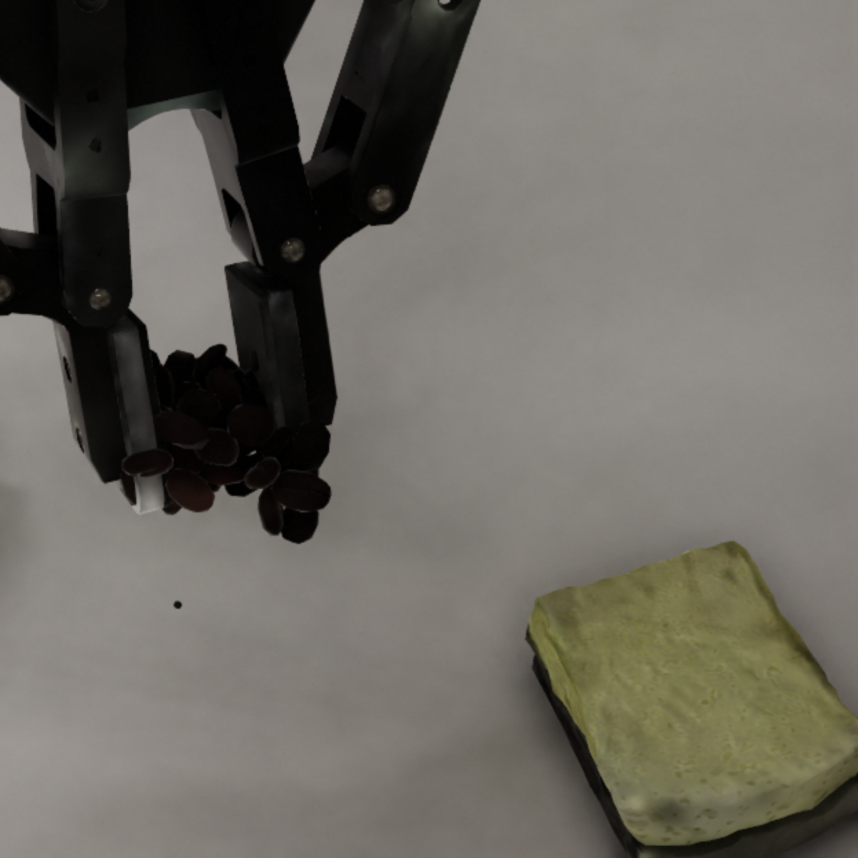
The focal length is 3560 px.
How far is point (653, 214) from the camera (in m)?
0.834
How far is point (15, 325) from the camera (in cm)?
81.2
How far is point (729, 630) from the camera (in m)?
0.711
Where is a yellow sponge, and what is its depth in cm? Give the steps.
Position in the image: (776, 766)
Opposite edges: (581, 764), (809, 651)
Size in pixels = sqrt((809 - 581)^2 + (764 - 651)^2) = 254 px
True size: about 5.1 cm
Depth = focal length * true size / size in pixels = 3560 * 5.1 / 254 = 71.5 cm
